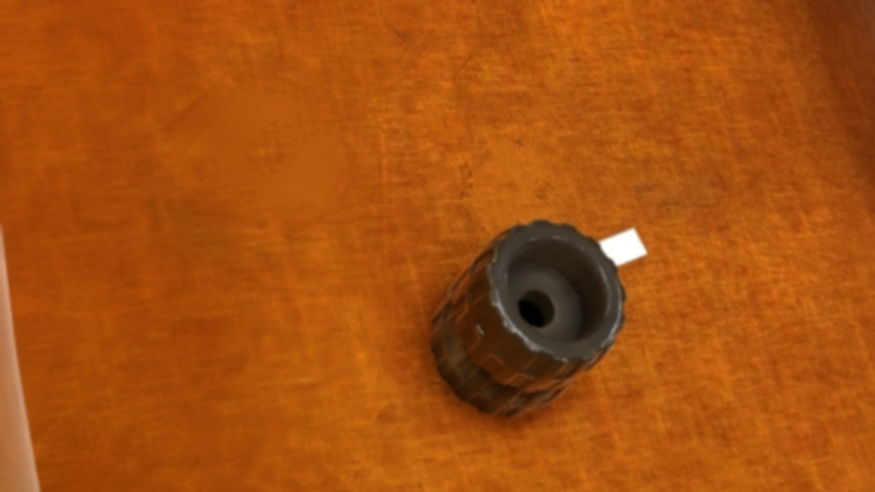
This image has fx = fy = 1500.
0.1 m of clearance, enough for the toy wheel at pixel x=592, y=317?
Yes.
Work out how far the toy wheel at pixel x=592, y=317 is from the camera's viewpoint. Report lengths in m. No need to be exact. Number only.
0.57
